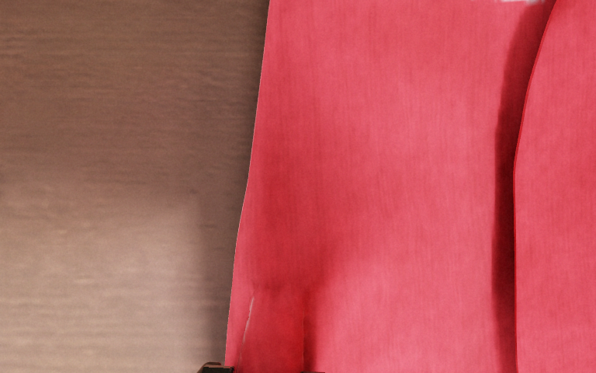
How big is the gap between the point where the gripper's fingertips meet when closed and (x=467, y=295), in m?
0.041

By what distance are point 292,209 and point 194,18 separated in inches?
1.87

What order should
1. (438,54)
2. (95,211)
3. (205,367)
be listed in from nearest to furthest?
(205,367)
(438,54)
(95,211)

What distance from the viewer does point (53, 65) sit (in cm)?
11.8

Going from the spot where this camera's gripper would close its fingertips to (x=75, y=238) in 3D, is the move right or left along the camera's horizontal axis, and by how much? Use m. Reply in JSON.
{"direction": "left", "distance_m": 0.042}

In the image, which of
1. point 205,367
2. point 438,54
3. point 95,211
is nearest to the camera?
point 205,367

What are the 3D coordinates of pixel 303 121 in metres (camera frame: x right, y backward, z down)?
(0.001, -0.102, -0.012)

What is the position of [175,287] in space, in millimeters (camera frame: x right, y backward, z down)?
(-27, -125, 22)

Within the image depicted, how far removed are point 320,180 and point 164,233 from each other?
42 mm

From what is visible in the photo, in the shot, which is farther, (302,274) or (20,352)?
(20,352)

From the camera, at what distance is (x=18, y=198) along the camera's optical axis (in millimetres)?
121

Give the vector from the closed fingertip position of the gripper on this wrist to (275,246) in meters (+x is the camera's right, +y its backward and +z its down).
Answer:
(0.001, -0.001, -0.025)

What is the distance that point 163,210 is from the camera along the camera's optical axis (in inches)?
4.82

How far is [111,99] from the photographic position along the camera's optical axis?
4.68 inches

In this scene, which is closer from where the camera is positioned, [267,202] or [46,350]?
[267,202]

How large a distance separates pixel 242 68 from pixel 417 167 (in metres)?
0.043

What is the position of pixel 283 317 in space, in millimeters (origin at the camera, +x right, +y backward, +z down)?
(-2, -85, 19)

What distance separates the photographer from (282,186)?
99 mm

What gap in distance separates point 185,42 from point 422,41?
0.048 m

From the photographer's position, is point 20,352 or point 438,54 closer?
point 438,54

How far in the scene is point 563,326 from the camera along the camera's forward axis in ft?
0.357

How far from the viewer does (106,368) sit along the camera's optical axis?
0.417 ft

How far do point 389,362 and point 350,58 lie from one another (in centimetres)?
5.5

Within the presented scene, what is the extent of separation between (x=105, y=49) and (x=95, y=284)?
5.0cm

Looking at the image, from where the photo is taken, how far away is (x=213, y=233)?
0.124 m

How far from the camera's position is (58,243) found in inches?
4.83
